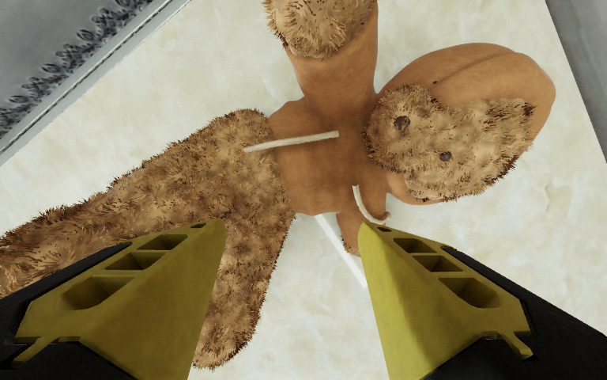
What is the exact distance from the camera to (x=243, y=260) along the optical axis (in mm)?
137

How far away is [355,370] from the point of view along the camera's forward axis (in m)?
0.245

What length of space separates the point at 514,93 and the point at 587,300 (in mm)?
320

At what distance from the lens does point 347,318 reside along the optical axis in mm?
231

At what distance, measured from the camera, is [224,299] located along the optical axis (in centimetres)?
13.4

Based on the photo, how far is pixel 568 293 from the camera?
0.719 ft

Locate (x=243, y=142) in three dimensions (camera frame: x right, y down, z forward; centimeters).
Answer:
(-4.0, -3.1, 12.4)

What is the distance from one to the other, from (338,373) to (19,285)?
31.3 cm

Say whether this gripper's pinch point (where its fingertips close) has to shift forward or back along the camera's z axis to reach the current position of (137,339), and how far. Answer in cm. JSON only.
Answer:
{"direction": "back", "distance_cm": 5.1}

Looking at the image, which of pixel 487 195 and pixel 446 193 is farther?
pixel 487 195

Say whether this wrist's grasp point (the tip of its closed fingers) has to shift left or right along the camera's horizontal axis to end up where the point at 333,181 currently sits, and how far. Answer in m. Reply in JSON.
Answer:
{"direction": "right", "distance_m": 0.026}

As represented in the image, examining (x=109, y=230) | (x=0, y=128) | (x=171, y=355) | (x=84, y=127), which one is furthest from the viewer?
(x=0, y=128)

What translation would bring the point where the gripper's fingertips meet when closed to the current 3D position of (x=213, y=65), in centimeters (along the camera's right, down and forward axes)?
(-8.2, -14.5, 8.5)

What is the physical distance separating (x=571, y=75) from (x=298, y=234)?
0.308 meters

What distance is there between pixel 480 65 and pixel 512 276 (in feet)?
0.847

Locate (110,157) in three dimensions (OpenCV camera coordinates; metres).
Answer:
(-0.207, -0.035, 0.199)

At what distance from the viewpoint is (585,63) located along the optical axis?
18.3 cm

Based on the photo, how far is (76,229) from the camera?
0.277 ft

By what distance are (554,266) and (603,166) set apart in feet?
0.380

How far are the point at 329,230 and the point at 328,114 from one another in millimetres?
133

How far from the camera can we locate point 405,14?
0.557ft

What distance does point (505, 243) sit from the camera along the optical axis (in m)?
0.209

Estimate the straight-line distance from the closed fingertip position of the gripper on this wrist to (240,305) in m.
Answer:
0.081

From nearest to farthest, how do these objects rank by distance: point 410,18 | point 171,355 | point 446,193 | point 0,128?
point 171,355 < point 446,193 < point 410,18 < point 0,128

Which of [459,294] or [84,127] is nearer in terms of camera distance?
[459,294]

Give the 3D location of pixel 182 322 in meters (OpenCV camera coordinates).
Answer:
(-0.040, 0.044, 0.062)

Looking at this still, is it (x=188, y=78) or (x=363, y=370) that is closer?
(x=188, y=78)
